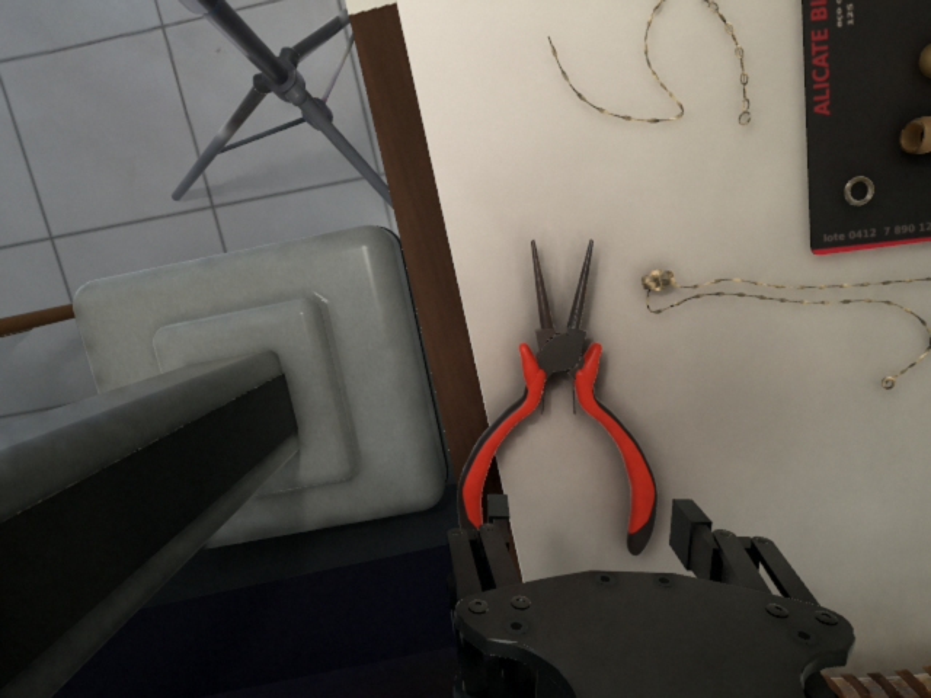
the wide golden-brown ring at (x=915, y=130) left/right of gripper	right
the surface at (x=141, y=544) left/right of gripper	left
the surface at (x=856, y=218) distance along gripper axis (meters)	0.053
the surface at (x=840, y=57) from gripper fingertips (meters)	0.210
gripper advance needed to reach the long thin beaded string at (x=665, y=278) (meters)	0.048
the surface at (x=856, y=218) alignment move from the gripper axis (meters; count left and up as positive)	-0.118, 0.110
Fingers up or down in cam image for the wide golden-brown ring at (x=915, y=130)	up
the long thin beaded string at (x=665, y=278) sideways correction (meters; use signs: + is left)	-0.038
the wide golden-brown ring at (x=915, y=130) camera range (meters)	0.216
